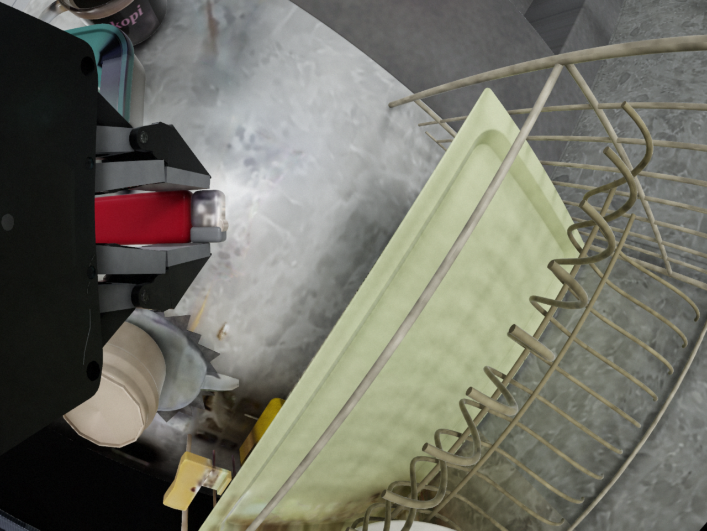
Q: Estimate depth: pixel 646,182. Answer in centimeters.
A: 27
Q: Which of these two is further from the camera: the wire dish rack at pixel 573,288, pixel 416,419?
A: pixel 416,419
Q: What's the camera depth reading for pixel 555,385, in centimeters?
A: 27
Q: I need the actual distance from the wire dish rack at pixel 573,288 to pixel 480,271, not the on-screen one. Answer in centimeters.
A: 15
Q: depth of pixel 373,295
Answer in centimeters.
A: 19
